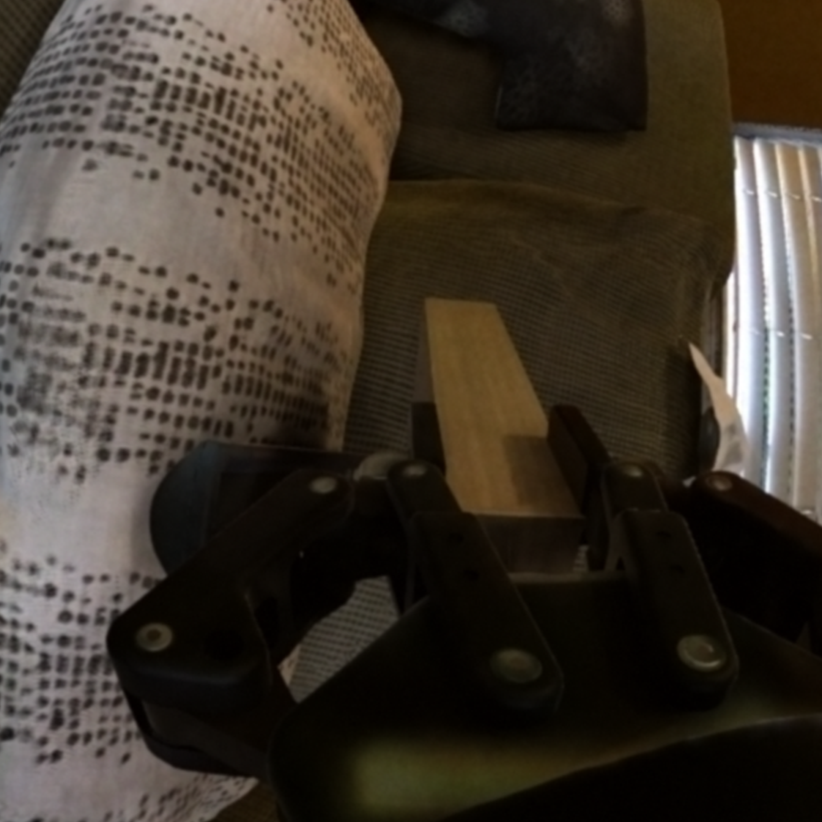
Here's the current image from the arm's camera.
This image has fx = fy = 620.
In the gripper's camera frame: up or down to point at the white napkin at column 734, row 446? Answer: Down from the camera's view.
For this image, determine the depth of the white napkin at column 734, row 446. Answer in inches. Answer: It's about 20.4 in away.
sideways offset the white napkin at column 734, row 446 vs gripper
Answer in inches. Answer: Maybe 10.9 in right.
